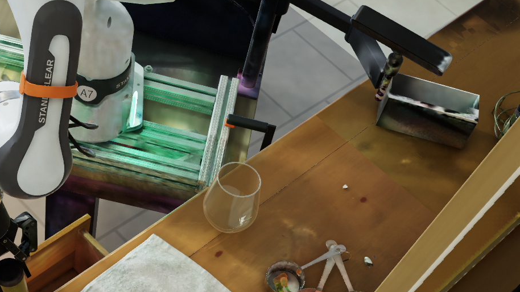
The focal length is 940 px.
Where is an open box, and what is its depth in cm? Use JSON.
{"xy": [438, 122], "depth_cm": 170.5}
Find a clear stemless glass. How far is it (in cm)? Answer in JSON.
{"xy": [231, 179], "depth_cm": 152.6}
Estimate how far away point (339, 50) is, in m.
3.147
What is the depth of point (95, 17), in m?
1.456
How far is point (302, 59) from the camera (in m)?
3.090
